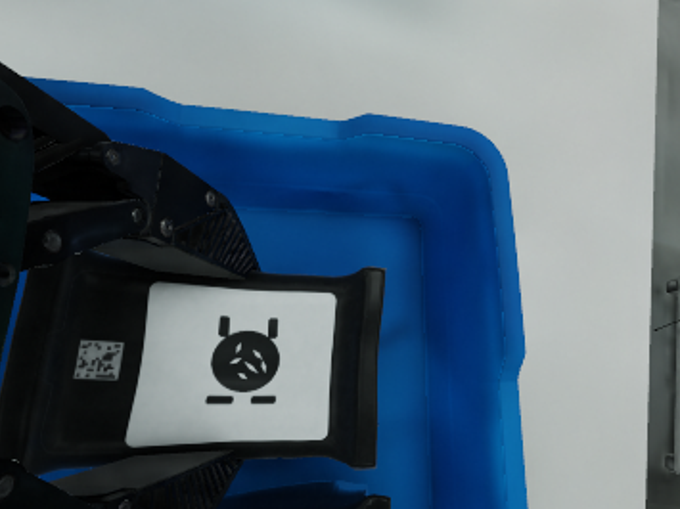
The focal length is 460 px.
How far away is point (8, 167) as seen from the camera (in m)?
0.080

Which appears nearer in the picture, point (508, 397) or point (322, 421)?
point (322, 421)

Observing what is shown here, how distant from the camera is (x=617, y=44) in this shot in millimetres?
390

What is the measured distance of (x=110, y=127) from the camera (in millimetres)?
219

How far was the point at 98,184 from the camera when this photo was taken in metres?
0.127

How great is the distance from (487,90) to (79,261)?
0.312 metres

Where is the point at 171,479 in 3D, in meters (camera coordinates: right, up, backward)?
(-0.044, -0.063, -0.140)

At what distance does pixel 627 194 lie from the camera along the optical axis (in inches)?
14.02

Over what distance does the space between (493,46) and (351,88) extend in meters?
0.132

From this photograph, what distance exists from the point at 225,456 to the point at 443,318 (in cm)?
13.5

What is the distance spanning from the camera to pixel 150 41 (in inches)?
13.54

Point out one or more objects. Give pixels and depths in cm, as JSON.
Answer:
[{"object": "black packet", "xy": [173, 389], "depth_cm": 17.0}]

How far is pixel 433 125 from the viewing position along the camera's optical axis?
0.727ft

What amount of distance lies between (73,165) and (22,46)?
0.895ft

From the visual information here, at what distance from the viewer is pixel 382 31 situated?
0.365 meters

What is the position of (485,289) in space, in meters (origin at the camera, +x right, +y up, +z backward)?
(0.074, -0.018, -0.218)

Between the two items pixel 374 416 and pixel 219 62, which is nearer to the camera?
pixel 374 416
